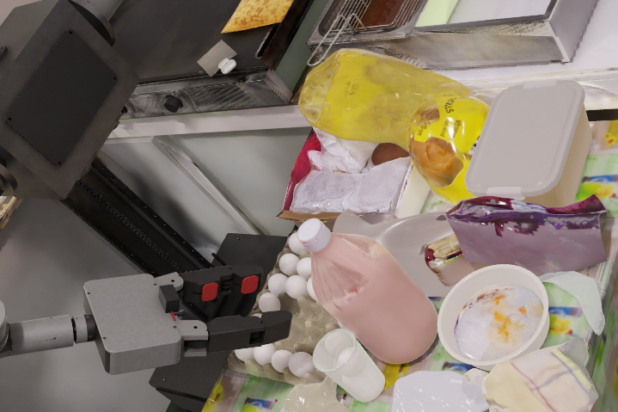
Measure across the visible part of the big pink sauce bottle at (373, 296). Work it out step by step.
Physical span: about 12.7 cm
Edges: (343, 325), (402, 269)
Apparent span = sqrt((402 - 343)^2 + (325 - 269)^2) = 81 px
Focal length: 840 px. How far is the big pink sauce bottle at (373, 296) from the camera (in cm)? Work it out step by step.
Distance from the camera = focal length * physical span / apparent span = 840 * 12.7 / 81 = 131.7 cm
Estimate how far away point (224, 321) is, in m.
1.292
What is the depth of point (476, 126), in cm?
148.0
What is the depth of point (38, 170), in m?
1.600
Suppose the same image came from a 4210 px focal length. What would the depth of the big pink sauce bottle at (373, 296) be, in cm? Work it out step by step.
Distance from the camera = focal length * physical span / apparent span = 4210 * 12.7 / 81 = 660.1 cm
